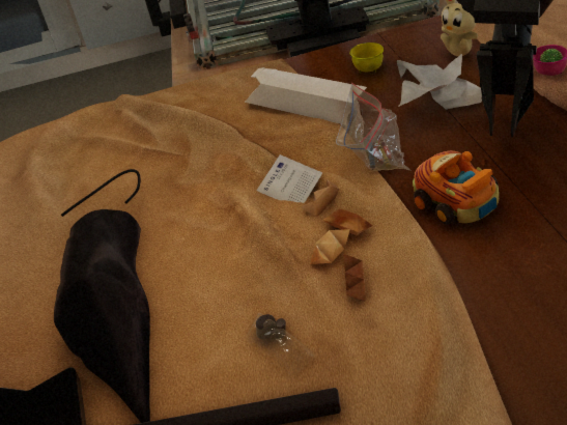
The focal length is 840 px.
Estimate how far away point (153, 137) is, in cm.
136.6
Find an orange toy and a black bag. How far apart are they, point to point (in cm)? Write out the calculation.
Orange toy: at (449, 190), depth ~ 111.1 cm
Black bag: at (98, 276), depth ~ 100.4 cm
Difference in the image plane ~ 43.5 cm
Depth difference = 111.1 - 100.4 = 10.7 cm
Distance = sqrt(difference in the image plane**2 + depth difference**2) = sqrt(43.5**2 + 10.7**2) = 44.8 cm
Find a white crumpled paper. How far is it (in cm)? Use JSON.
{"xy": [454, 95], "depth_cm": 138.4}
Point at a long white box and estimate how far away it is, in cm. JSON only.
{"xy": [311, 98], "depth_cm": 135.8}
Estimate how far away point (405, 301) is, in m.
1.010
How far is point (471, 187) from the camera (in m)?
1.086
